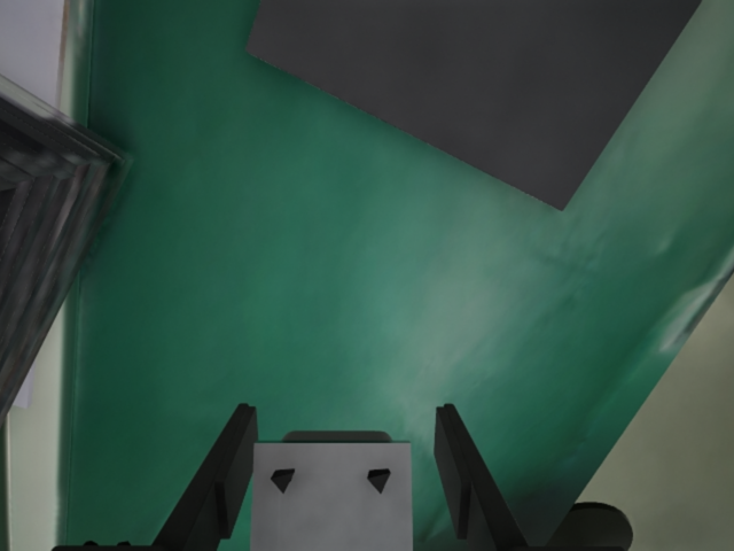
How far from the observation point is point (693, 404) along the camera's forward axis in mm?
1237

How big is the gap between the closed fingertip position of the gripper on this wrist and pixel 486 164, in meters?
0.154

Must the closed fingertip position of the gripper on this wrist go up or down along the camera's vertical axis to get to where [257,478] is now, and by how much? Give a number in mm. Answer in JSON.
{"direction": "up", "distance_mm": 28}

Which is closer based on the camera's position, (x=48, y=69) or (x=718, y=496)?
(x=48, y=69)

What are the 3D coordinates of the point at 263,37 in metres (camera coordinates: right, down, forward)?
(-0.051, -0.116, 0.196)

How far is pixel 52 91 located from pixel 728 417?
172.3 cm

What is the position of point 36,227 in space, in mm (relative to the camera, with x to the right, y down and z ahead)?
(-149, -21, 178)

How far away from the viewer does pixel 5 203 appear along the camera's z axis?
0.483 ft

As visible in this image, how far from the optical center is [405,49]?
0.656ft

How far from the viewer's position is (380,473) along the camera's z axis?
0.068 m

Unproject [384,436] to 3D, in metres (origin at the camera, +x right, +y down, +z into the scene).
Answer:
(0.003, 0.032, 0.082)

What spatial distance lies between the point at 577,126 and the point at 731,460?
5.466 ft

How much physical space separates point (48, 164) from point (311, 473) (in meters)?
0.187

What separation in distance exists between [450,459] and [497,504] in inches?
1.00

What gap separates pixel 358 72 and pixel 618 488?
5.370ft

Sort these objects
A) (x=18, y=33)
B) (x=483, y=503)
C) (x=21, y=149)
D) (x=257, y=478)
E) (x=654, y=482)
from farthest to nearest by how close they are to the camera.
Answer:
(x=654, y=482), (x=18, y=33), (x=21, y=149), (x=483, y=503), (x=257, y=478)

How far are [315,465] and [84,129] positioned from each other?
0.757 feet

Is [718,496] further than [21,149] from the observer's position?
Yes

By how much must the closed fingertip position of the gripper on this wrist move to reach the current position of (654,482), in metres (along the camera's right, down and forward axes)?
(0.948, 0.616, 1.188)

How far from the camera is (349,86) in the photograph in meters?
0.205

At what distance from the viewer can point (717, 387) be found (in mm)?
1216

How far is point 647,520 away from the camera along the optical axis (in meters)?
1.417

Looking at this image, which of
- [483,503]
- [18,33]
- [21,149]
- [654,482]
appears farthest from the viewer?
[654,482]

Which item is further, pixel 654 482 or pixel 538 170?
pixel 654 482

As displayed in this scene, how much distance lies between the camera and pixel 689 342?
1157mm

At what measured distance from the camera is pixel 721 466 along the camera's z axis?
133.1cm

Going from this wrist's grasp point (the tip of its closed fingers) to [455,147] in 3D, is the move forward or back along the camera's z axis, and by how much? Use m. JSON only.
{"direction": "forward", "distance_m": 0.053}
